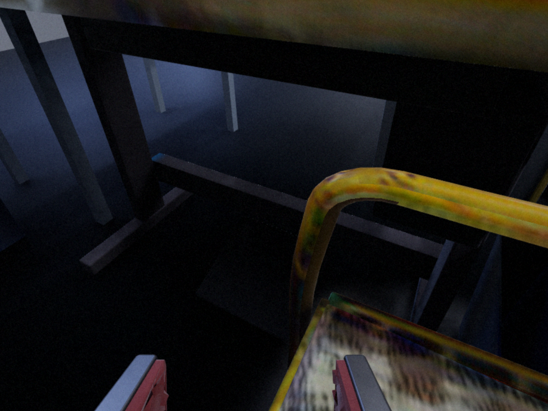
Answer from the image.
- If you stretched a string from the point at (350, 200) straight to the point at (342, 152), how long would it be? In inches, please. Answer in a sentence.
- The direct distance between the point at (350, 200) and the point at (342, 152) works out to 51.6 inches.
- The point at (350, 200) — depth? In inches, please. Answer in a sentence.
- The camera is separated from the point at (350, 200) by 7.7 inches.
- Depth estimate for the point at (444, 196), please. In inches, please. Answer in a sentence.
- From the lens, the point at (444, 196) is about 6.7 inches away.
- Give me the depth of the point at (342, 152). In inches, please. Answer in a sentence.
- Measured from the camera, the point at (342, 152) is 57.3 inches away.
